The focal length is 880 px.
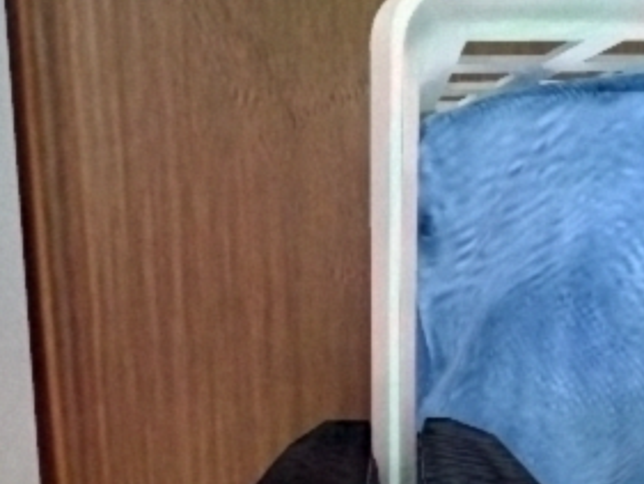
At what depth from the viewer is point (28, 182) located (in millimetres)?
155

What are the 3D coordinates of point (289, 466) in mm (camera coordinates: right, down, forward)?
(-4, 27, 108)

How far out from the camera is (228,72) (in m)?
0.158

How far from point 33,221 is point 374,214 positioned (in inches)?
2.96

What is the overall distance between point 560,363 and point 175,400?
0.239 feet

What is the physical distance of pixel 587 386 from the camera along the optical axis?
16.3 cm

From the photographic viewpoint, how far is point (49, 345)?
162mm

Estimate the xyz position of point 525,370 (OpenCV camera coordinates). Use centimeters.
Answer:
(3.9, 2.4, 16.6)

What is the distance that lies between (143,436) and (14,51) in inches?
2.90

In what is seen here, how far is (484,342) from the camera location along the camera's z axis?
16.8cm

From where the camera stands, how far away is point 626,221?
0.157m

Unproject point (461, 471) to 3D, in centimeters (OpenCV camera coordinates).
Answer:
(1.7, 2.7, 10.6)

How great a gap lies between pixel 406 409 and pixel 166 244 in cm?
6.4

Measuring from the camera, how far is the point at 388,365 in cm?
10.5

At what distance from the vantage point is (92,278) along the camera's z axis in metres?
0.161

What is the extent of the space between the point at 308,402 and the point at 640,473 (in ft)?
0.222

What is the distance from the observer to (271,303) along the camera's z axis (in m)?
0.169
